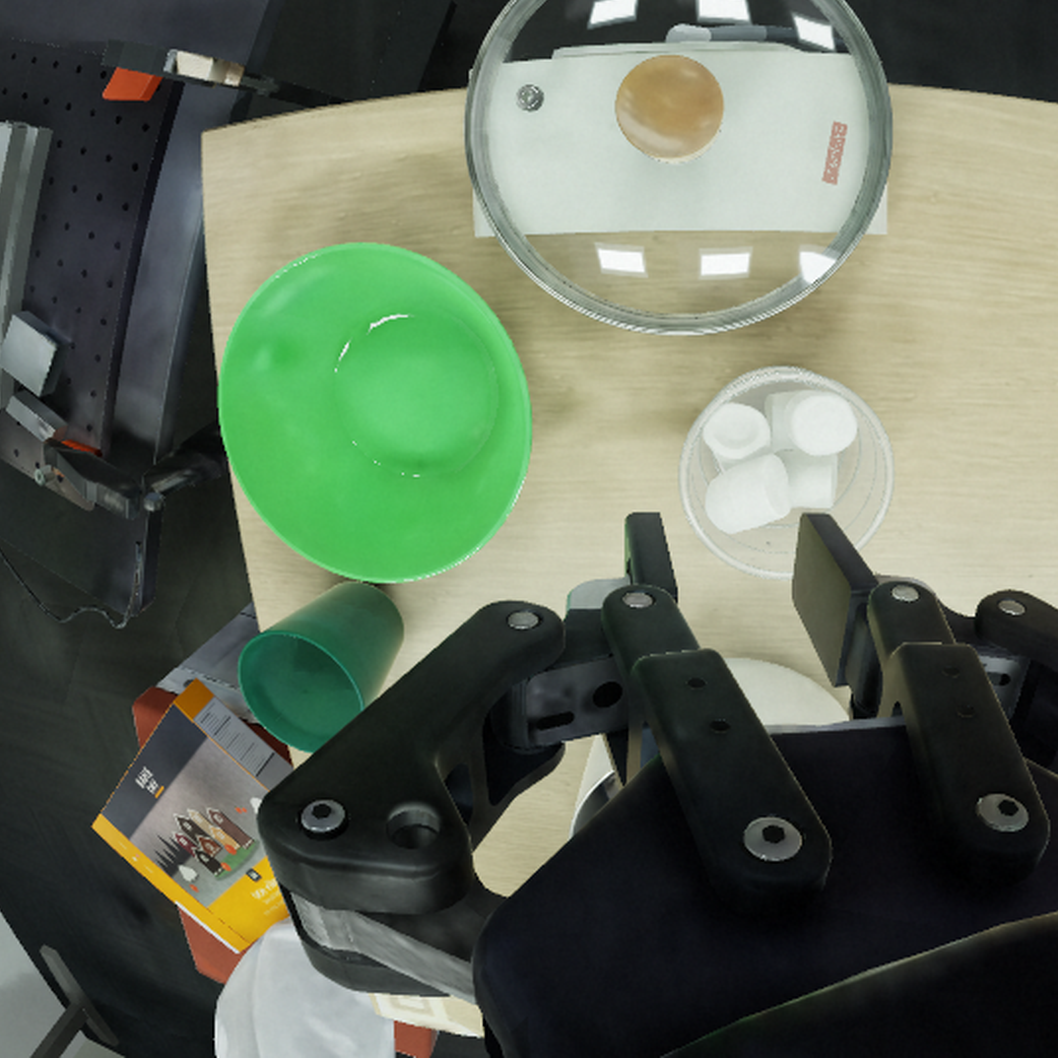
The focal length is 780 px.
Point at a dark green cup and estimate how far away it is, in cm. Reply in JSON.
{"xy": [288, 682], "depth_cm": 41.0}
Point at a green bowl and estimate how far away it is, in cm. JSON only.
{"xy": [426, 381], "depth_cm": 39.3}
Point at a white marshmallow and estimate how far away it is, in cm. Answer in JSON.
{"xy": [741, 497], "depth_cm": 33.5}
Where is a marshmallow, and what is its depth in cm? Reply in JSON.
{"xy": [826, 432], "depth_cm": 31.4}
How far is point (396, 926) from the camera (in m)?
0.072
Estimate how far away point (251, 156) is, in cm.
37.0
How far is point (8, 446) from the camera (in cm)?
46.8
